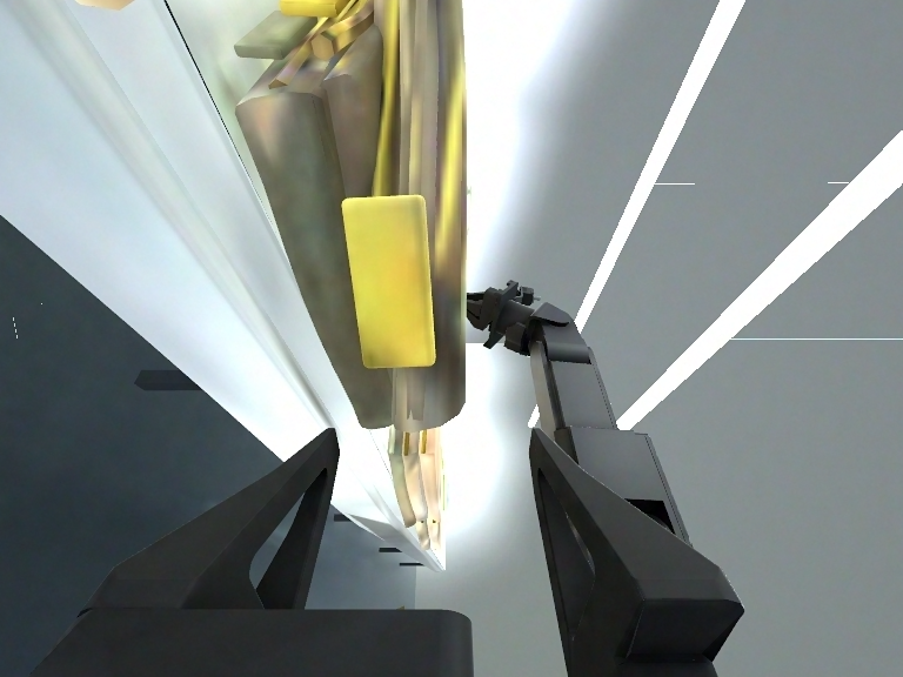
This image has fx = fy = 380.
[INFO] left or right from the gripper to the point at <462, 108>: right
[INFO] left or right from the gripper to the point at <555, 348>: right
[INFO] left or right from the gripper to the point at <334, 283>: left
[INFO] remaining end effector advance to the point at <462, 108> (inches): 3
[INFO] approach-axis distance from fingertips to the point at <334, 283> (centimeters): 17
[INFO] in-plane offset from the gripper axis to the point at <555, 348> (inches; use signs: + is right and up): 6, -6
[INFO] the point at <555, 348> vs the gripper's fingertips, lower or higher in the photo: higher
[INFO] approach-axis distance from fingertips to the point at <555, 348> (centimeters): 32
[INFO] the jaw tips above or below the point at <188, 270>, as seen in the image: below
